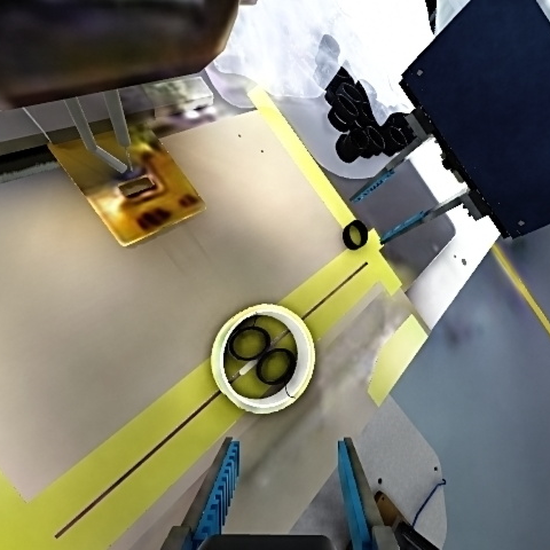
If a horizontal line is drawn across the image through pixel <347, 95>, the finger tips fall below it.
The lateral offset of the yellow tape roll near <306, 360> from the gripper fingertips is 1.2 cm right.
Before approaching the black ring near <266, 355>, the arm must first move 2.3 cm left and 1.8 cm up.
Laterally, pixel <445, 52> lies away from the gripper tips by 11.0 cm right.
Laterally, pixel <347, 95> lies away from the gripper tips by 7.0 cm right.
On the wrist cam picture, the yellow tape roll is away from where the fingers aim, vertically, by 1.1 cm up.
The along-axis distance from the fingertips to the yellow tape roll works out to 10.2 cm.
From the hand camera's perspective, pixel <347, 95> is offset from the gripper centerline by 32.5 cm up.
